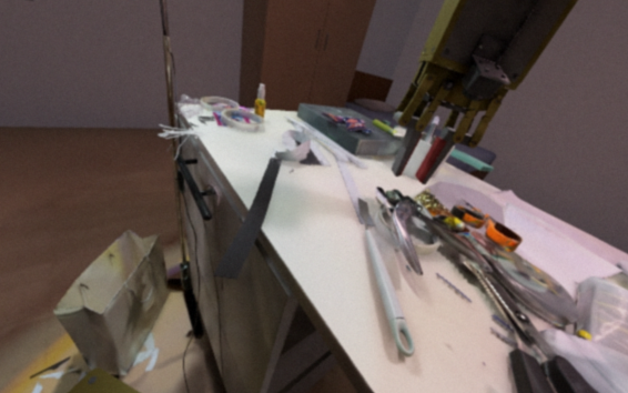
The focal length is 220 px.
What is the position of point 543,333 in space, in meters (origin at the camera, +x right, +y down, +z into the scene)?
(0.221, 0.132, 0.207)

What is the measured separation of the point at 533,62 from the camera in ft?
0.650

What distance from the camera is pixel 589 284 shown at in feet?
0.872

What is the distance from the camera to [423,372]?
159mm

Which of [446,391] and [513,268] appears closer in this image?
[446,391]

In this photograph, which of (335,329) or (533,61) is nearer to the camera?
(335,329)

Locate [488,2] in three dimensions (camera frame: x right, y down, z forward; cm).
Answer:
(14.7, -16.3, 18.1)

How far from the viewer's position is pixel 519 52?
0.195 m

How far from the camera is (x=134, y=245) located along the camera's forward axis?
74.0 centimetres

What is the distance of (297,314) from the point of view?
262 mm

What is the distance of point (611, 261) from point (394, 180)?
384 mm

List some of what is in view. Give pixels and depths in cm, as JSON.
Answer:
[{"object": "orange scissors", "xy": [493, 232], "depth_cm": 25.2}, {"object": "long pale strip", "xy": [354, 191], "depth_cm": 35.5}, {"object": "craft scraper", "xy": [383, 281], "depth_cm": 20.4}, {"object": "long black strip", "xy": [251, 221], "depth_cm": 24.2}, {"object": "paper bag", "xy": [124, 289], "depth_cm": 58.2}]

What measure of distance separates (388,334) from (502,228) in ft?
0.750

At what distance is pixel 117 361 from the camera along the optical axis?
632 mm

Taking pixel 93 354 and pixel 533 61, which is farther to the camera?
pixel 93 354

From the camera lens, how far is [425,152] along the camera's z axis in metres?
0.428

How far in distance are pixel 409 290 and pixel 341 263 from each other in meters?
0.073

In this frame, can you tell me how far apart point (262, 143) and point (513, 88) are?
1.203ft
